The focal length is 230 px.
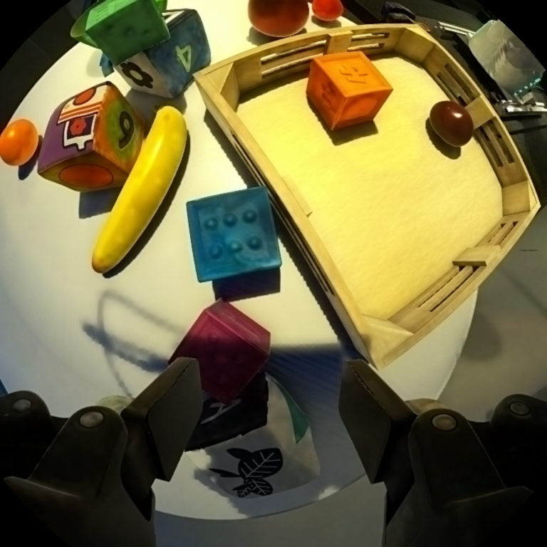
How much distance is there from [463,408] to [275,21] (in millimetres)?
943

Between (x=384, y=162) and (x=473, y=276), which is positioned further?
(x=384, y=162)

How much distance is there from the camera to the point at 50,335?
20.0 cm

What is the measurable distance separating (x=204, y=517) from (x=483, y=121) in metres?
0.679

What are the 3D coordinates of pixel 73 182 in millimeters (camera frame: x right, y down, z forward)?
(-190, -86, 154)

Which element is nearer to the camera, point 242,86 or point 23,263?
point 242,86

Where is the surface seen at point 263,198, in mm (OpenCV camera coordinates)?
(-6, -47, 142)

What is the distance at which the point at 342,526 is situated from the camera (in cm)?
30.3

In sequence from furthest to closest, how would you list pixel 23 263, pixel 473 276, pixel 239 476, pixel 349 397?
pixel 23 263, pixel 473 276, pixel 239 476, pixel 349 397

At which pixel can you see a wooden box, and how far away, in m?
(411, 215), 0.192 m

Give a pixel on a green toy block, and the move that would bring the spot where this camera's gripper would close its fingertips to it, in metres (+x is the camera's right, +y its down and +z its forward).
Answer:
[131, 49], offset (-0.117, -0.224, 0.028)

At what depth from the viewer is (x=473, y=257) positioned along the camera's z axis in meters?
0.167

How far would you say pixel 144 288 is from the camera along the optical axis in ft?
0.648

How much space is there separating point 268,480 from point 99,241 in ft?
0.777

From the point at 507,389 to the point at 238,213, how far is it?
33.87 inches

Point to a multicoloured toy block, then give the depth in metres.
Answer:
[95,134], 0.119 metres

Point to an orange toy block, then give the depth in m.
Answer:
[330, 86], 0.147 m

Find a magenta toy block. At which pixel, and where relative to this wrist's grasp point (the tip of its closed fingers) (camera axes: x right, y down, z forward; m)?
(233, 333), offset (-0.025, 0.000, 0.071)

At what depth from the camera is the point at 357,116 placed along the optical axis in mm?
176

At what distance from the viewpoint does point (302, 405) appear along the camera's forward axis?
0.203m

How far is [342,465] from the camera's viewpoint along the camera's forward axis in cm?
20.8

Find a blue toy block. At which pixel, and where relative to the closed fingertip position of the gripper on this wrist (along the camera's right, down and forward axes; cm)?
(217, 226), offset (-3.5, -6.9, 7.0)

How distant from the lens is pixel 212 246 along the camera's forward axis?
145 mm
